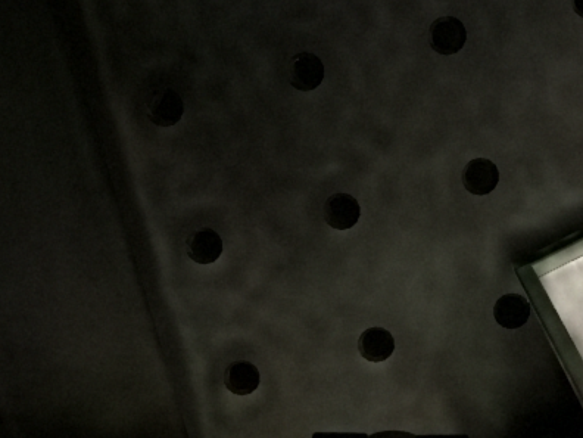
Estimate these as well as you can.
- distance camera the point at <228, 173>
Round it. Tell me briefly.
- Looks like 0.20 meters.
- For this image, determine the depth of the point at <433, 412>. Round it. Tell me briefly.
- It's 0.20 meters away.
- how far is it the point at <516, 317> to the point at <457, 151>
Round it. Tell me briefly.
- Best guess: 0.03 meters.
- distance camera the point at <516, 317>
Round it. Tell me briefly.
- Estimated at 0.20 meters.
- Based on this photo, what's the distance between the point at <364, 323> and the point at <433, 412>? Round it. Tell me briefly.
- approx 0.02 meters
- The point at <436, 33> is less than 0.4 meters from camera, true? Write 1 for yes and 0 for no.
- 1
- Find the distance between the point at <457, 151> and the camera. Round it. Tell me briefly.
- Maybe 0.19 meters.
